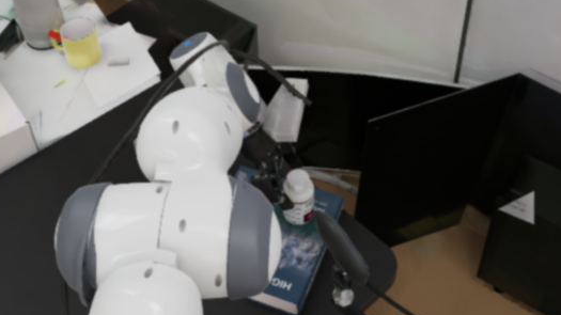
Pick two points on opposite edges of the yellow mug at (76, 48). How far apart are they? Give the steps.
Real size ≈ 11.8 cm
Opposite edges: (69, 19), (81, 68)
Size in the image = sqrt((81 - 69)^2 + (68 - 19)^2) = 50 px
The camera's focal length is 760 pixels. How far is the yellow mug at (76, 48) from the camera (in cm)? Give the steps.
Depth = focal length * real size / size in the image = 760 * 11.8 / 50 = 179.4 cm
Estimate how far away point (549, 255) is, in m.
1.83
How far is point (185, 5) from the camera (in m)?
2.24
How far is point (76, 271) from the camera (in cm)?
69.6
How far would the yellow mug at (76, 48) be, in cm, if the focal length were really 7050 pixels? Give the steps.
Depth = focal length * real size / size in the image = 7050 * 11.8 / 50 = 1663.8 cm
